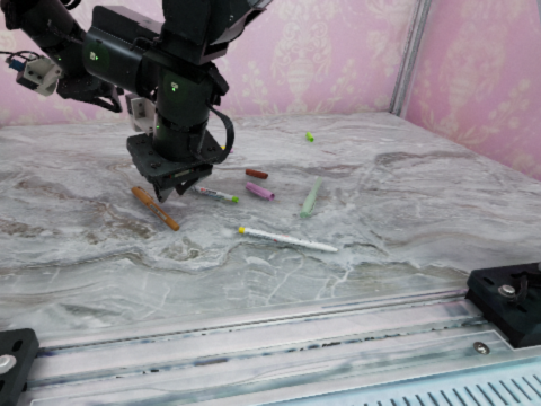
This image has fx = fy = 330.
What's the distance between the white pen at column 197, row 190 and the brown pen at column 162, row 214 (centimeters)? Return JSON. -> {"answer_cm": 9.3}
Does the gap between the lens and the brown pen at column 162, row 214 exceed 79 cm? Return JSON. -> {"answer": false}
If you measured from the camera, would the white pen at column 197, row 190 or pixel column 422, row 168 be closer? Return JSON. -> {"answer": "white pen at column 197, row 190"}
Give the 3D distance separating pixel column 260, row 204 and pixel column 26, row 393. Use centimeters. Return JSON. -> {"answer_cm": 35.8}
